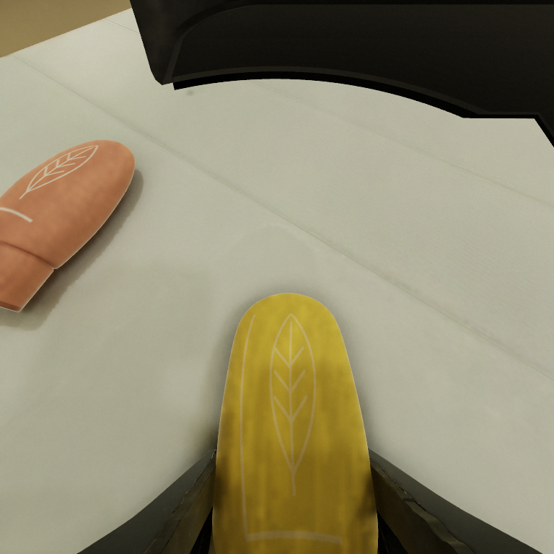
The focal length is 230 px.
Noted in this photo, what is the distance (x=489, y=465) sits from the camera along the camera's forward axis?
0.262ft

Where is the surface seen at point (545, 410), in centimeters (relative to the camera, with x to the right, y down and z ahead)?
(10.4, 5.1, 8.7)

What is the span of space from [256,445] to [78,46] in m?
0.363

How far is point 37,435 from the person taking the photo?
0.277 ft

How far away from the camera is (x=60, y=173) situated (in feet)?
0.346

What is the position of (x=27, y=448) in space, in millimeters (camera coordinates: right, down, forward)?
(-92, 63, 83)

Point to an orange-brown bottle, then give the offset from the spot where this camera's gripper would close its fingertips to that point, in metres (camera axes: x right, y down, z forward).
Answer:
(31, 208), offset (-0.109, -0.094, 0.019)

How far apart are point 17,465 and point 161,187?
0.451 ft

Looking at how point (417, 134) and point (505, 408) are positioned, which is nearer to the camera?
point (505, 408)

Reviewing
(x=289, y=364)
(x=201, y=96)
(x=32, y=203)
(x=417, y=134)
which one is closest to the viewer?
(x=289, y=364)

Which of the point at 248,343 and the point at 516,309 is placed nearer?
the point at 248,343

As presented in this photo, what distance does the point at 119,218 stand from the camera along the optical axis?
12.8 cm

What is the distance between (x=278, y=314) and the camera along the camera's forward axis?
8.1cm

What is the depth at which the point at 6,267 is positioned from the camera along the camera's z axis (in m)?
0.088

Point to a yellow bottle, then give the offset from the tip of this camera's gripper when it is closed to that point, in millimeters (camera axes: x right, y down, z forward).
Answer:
(292, 380), offset (0, -34, -10)

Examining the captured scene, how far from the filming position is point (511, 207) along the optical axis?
5.12 inches

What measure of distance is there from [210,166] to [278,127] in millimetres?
60

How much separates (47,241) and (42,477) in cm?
8.9

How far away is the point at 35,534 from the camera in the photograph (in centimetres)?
7.3
